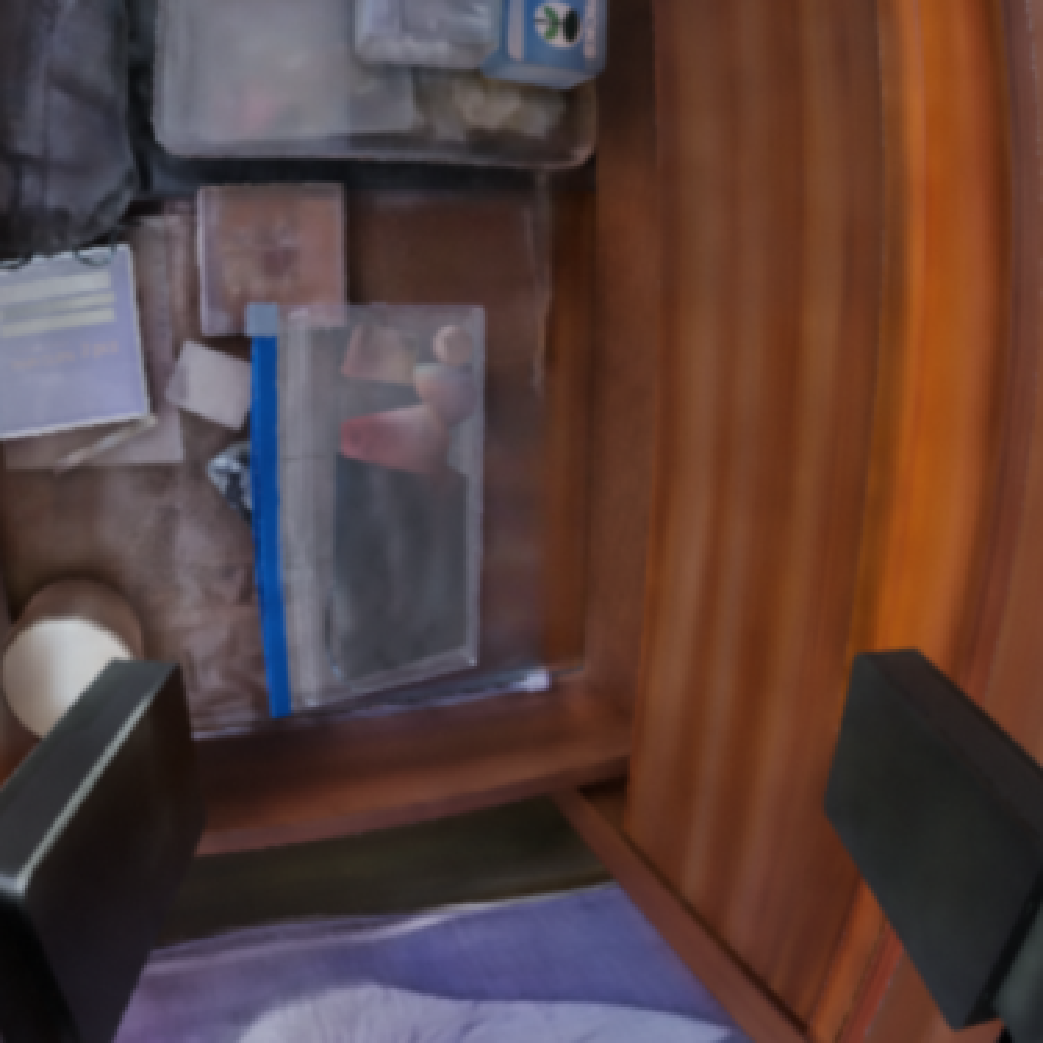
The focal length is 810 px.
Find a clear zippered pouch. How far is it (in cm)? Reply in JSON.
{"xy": [325, 464], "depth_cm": 36.2}
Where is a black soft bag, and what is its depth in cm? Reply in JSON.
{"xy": [76, 151], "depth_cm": 29.1}
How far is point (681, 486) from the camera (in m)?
0.297
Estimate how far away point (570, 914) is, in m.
0.354
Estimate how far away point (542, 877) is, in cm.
42.3
